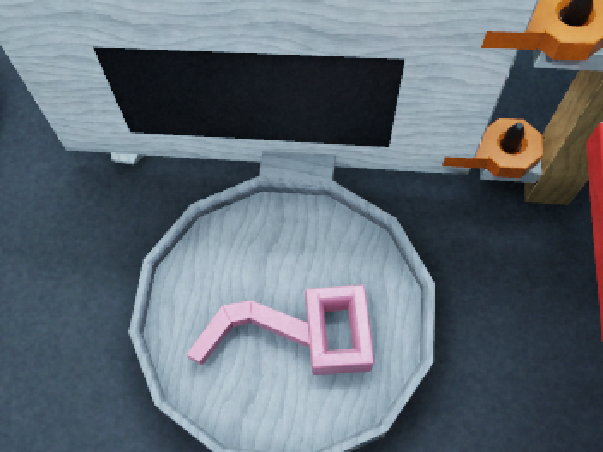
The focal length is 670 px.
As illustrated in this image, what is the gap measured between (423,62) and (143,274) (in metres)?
0.128

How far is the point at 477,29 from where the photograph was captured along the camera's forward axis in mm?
209

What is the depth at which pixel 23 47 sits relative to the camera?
0.761 feet

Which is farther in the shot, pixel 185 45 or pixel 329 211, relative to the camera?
pixel 329 211

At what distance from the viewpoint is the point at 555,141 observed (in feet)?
0.866

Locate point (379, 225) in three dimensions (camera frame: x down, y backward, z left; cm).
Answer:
(0.0, -26.9, -3.1)

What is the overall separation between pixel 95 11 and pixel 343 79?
0.280 ft

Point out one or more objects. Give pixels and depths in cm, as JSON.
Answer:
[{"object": "door", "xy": [201, 77], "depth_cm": 24.0}, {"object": "pink toy utensil", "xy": [345, 360], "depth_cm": 23.4}]

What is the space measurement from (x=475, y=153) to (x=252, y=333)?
111 mm

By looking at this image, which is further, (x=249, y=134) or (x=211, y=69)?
(x=249, y=134)

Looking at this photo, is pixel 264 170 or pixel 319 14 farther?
pixel 264 170

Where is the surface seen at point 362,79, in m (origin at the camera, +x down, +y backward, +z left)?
(-0.050, -0.234, -0.020)

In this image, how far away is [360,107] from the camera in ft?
0.813

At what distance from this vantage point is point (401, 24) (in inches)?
8.25

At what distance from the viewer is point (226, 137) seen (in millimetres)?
273

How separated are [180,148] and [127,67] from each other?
0.052m

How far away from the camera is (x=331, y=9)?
0.206m

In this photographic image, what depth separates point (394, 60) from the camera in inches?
8.83
